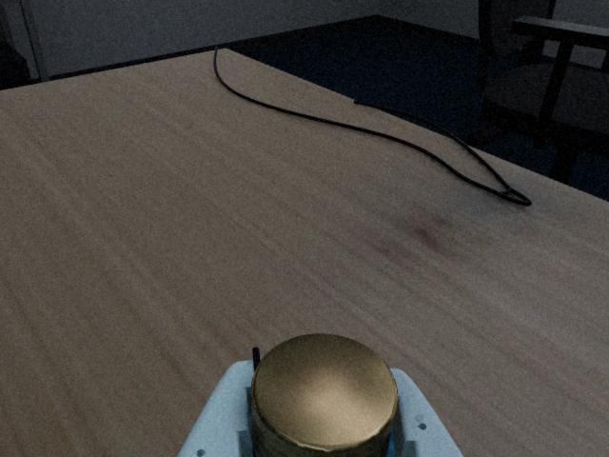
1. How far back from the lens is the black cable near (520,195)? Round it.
46 cm or so.
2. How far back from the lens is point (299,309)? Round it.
34 cm or so.
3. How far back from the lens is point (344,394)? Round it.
10 cm or so.
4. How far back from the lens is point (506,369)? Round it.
30 cm or so.
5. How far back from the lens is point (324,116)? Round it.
62 cm or so.
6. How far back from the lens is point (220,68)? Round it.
77 cm or so.
